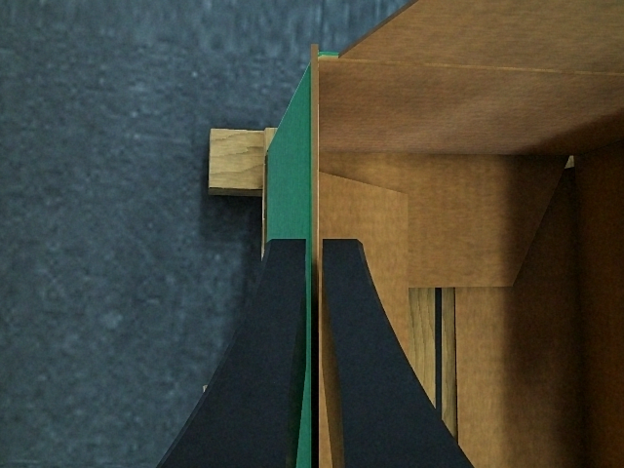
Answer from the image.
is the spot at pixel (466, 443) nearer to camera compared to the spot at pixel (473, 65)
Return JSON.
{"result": false}
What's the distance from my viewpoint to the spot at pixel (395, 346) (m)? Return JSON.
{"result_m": 0.095}
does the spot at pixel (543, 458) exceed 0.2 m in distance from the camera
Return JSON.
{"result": true}
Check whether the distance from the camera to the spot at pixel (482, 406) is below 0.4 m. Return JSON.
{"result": true}
